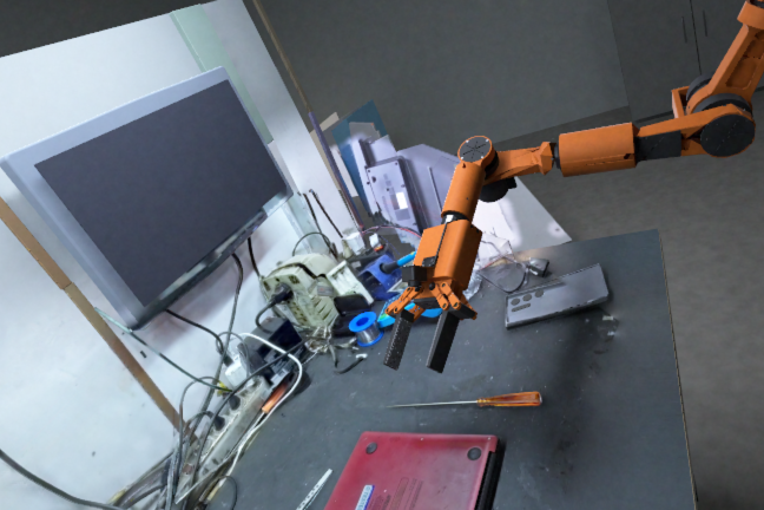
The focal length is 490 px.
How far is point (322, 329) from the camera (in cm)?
110.3
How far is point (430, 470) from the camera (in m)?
0.644
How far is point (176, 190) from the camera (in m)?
0.863
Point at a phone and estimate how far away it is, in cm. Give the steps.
Location: (554, 301)
Endpoints: (505, 314), (604, 281)
Apparent size = sqrt((604 - 505)^2 + (314 - 281)^2) = 104 px
True size: about 17.3 cm
Depth = focal length * true size / apparent size = 490 * 17.3 / 104 = 81.5 cm
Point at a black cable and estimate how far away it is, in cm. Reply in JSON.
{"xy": [222, 361], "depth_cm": 92.3}
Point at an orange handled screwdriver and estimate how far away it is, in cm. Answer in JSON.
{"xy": [537, 400], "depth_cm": 67.5}
